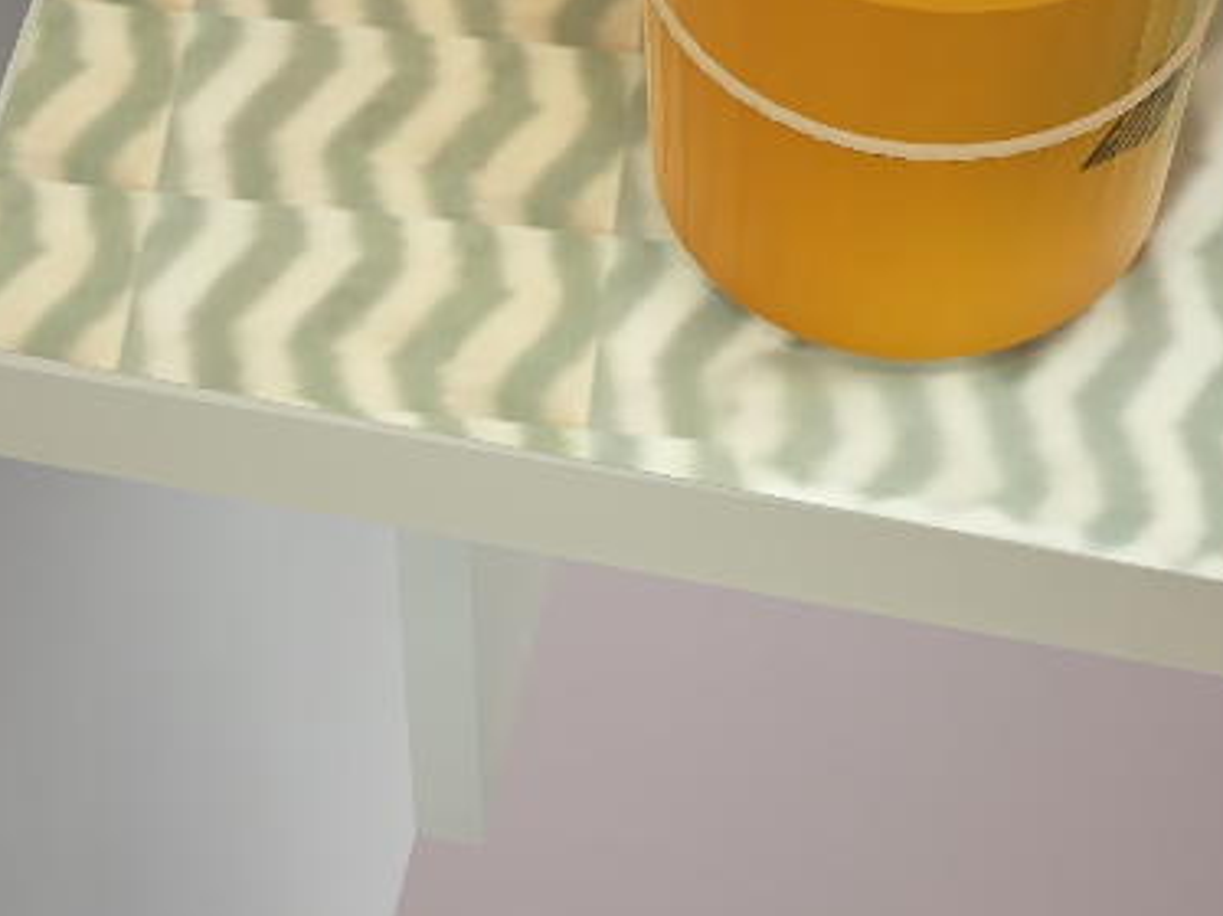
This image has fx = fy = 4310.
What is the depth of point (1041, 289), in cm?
72.8
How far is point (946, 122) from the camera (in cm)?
67.7
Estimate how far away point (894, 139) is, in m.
0.682
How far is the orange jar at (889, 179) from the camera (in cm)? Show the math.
Real span ≈ 8.7 cm
Opposite edges: (650, 154), (1157, 208)
Span in the image = √((1157 − 650)² + (208 − 154)²) = 510 px
Distance from the camera = focal length × real span / span in the image = 4310 × 8.7 / 510 = 73.5 cm
